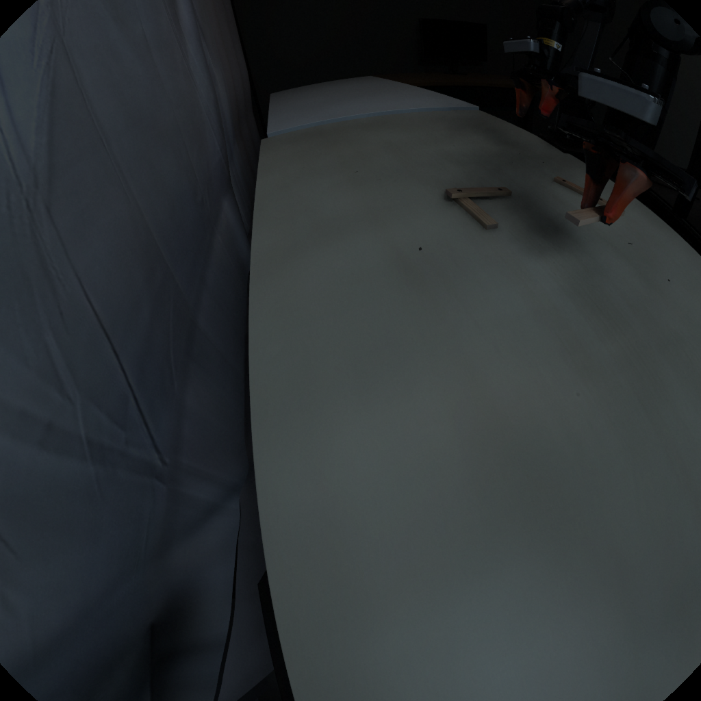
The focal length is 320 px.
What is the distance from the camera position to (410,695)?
0.363 ft

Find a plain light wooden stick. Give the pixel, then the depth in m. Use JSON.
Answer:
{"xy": [491, 224], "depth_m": 0.349}

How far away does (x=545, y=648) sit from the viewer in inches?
4.42

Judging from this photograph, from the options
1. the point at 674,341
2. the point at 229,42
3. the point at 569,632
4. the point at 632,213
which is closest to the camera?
the point at 569,632

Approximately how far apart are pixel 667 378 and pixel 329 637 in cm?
35.1

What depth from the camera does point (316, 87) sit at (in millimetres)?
1419

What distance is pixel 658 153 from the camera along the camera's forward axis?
99.9 cm

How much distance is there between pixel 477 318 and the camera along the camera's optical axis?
274 mm

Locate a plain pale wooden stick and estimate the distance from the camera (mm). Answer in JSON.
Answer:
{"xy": [582, 218], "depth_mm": 231}

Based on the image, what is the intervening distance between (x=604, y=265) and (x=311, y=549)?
0.421 m

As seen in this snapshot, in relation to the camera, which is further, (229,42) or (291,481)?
(229,42)

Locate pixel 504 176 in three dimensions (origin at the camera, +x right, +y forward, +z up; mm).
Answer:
(259, 450, 294)

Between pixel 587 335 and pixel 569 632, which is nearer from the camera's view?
pixel 569 632

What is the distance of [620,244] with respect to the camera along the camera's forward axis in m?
0.319

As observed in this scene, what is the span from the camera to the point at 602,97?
5.55 inches

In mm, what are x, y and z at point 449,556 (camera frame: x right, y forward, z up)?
(61, 165, -127)

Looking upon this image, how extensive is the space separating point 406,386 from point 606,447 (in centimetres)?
16.9

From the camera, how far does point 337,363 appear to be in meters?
0.265

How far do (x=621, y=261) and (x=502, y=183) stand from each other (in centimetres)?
22.7
